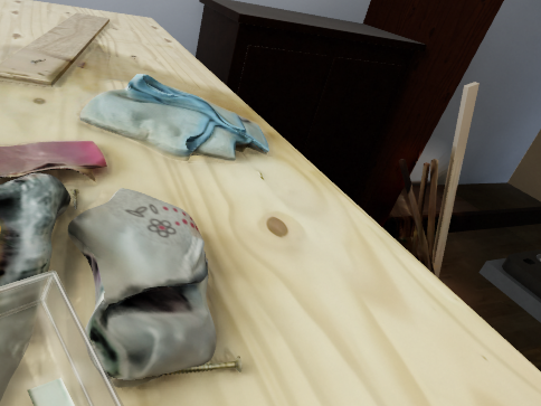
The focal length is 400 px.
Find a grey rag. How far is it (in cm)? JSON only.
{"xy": [154, 332], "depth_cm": 16.5}
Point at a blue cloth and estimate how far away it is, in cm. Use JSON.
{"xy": [160, 113], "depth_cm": 38.7}
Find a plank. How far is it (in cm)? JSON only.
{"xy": [60, 37], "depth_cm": 63.7}
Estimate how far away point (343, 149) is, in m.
1.529
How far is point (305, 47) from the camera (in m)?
1.257
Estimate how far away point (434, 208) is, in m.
1.391
